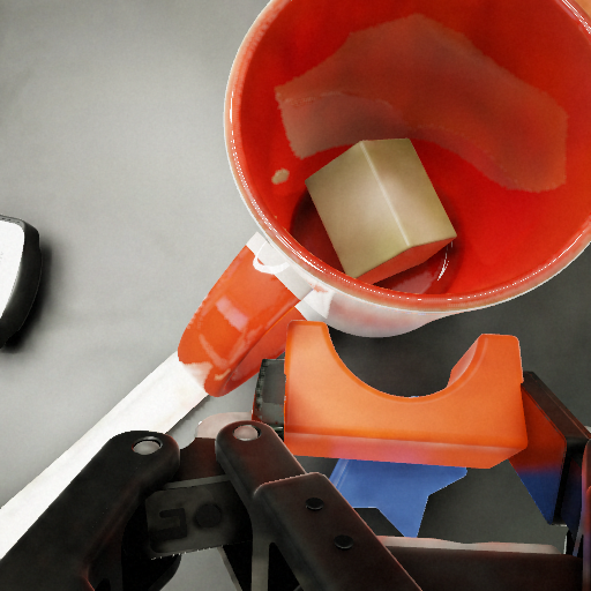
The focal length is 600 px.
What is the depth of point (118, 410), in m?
0.229
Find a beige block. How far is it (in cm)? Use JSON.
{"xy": [367, 180], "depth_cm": 19.9}
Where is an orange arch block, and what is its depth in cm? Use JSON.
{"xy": [388, 423], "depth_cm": 14.6}
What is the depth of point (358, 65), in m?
0.178
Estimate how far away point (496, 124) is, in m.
0.181
